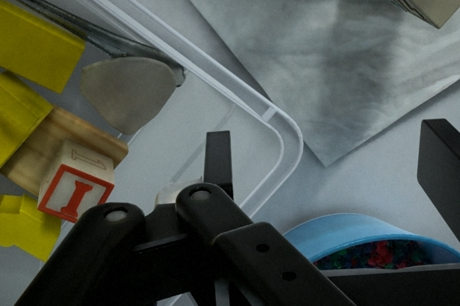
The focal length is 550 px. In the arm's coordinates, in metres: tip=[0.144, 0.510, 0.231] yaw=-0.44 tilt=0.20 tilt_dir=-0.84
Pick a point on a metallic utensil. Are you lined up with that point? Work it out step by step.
Metallic utensil: at (81, 27)
Spot straight below the gripper: (227, 27)
Gap right in the picture ≈ -0.076 m
Gap up in the picture ≈ 0.012 m
Picture right, in the arm's axes = (cos(yaw), sin(yaw)) = (cos(-0.44), sin(-0.44)) = (0.905, -0.426)
Picture up, in the arm's axes = (-sin(yaw), cos(yaw)) = (0.426, 0.905)
Move = gap right × picture right + gap up × picture up = -0.076 × (0.905, -0.426) + 0.012 × (0.426, 0.905) = (-0.064, 0.043) m
New position = tip + move = (0.144, 0.510) + (-0.064, 0.043) = (0.080, 0.553) m
Distance to move = √((-0.064)² + 0.043²) = 0.077 m
Lined up (within 0.02 m)? 0.077 ≥ 0.02, so no
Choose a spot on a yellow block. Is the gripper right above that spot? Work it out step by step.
Yellow block: at (18, 32)
Spot straight below the gripper: (227, 27)
Gap right in the picture ≈ -0.106 m
Gap up in the picture ≈ 0.013 m
Picture right, in the arm's axes = (cos(yaw), sin(yaw)) = (cos(-0.44), sin(-0.44)) = (0.905, -0.426)
Picture up, in the arm's axes = (-sin(yaw), cos(yaw)) = (0.426, 0.905)
Move = gap right × picture right + gap up × picture up = -0.106 × (0.905, -0.426) + 0.013 × (0.426, 0.905) = (-0.090, 0.057) m
New position = tip + move = (0.144, 0.510) + (-0.090, 0.057) = (0.054, 0.567) m
Distance to move = √((-0.090)² + 0.057²) = 0.107 m
Lined up (within 0.02 m)? 0.107 ≥ 0.02, so no
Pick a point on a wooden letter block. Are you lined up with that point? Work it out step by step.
Wooden letter block: at (65, 177)
Spot straight below the gripper: (227, 27)
Gap right in the picture ≈ -0.096 m
Gap up in the picture ≈ -0.057 m
Picture right, in the arm's axes = (cos(yaw), sin(yaw)) = (cos(-0.44), sin(-0.44)) = (0.905, -0.426)
Picture up, in the arm's axes = (-sin(yaw), cos(yaw)) = (0.426, 0.905)
Move = gap right × picture right + gap up × picture up = -0.096 × (0.905, -0.426) + (-0.057) × (0.426, 0.905) = (-0.111, -0.011) m
New position = tip + move = (0.144, 0.510) + (-0.111, -0.011) = (0.033, 0.499) m
Distance to move = √((-0.111)² + (-0.011)²) = 0.112 m
Lined up (within 0.02 m)? 0.112 ≥ 0.02, so no
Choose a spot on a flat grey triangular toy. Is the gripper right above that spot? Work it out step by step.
Flat grey triangular toy: at (103, 84)
Spot straight below the gripper: (227, 27)
Gap right in the picture ≈ -0.071 m
Gap up in the picture ≈ -0.021 m
Picture right, in the arm's axes = (cos(yaw), sin(yaw)) = (cos(-0.44), sin(-0.44)) = (0.905, -0.426)
Picture up, in the arm's axes = (-sin(yaw), cos(yaw)) = (0.426, 0.905)
Move = gap right × picture right + gap up × picture up = -0.071 × (0.905, -0.426) + (-0.021) × (0.426, 0.905) = (-0.073, 0.011) m
New position = tip + move = (0.144, 0.510) + (-0.073, 0.011) = (0.071, 0.521) m
Distance to move = √((-0.073)² + 0.011²) = 0.074 m
Lined up (within 0.02 m)? 0.074 ≥ 0.02, so no
